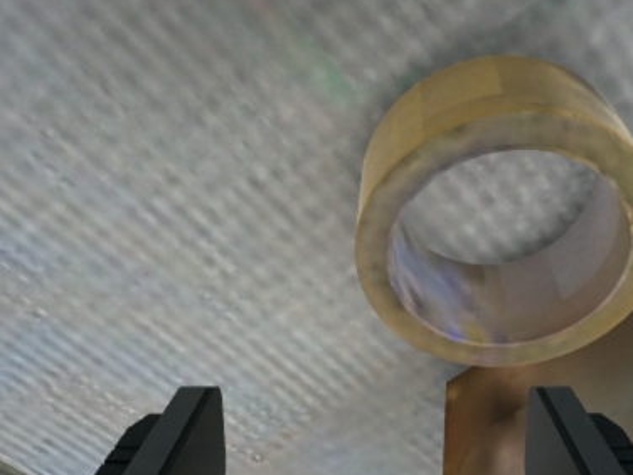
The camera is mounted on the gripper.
the yellow tape roll_width	0.096 metres
